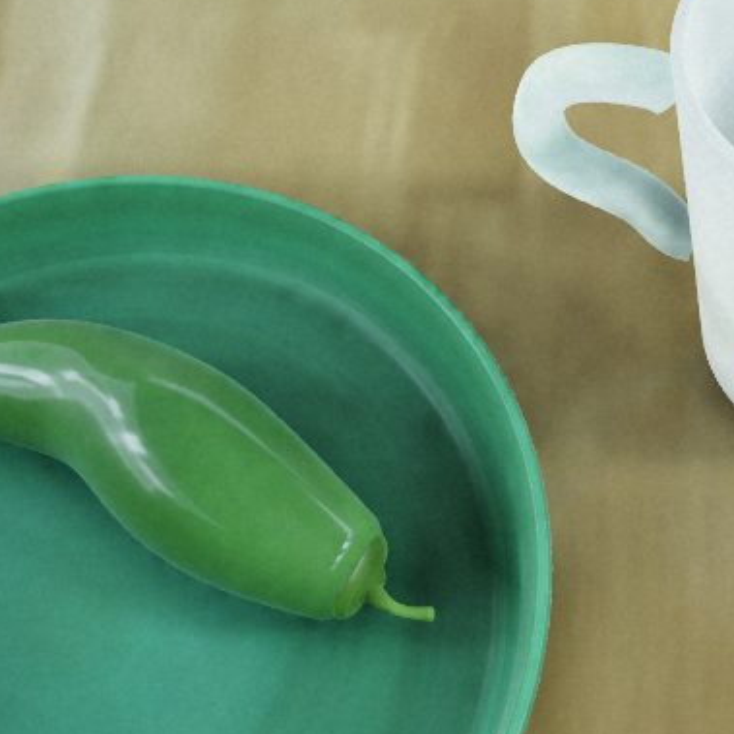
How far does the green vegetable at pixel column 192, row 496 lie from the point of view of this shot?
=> ~29.0 centimeters
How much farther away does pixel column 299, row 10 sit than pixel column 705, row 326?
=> ~8.7 centimeters
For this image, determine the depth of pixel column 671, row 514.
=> ~31.1 centimeters
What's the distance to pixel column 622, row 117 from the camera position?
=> ~36.4 centimeters
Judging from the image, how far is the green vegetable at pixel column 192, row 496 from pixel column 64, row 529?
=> ~4.8 centimeters
